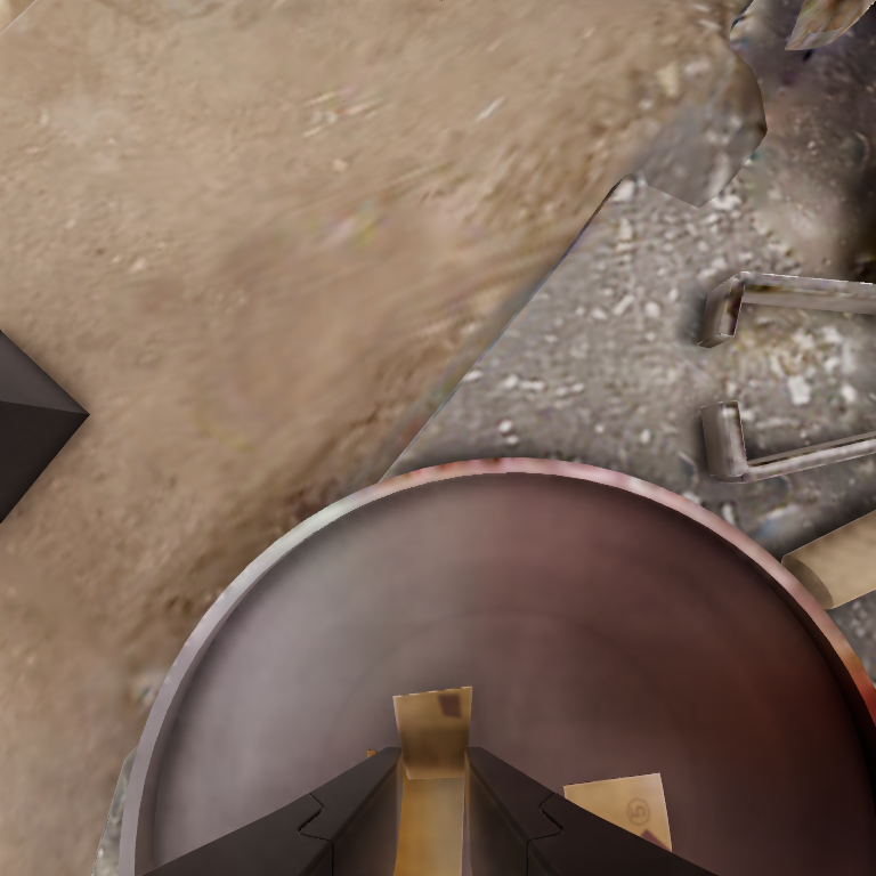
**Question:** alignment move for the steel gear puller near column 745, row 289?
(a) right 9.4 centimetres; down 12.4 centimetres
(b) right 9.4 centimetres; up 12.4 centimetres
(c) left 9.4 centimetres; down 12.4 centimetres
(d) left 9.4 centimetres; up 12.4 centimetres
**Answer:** b

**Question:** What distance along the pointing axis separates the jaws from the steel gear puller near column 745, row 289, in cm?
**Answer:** 2.1 centimetres

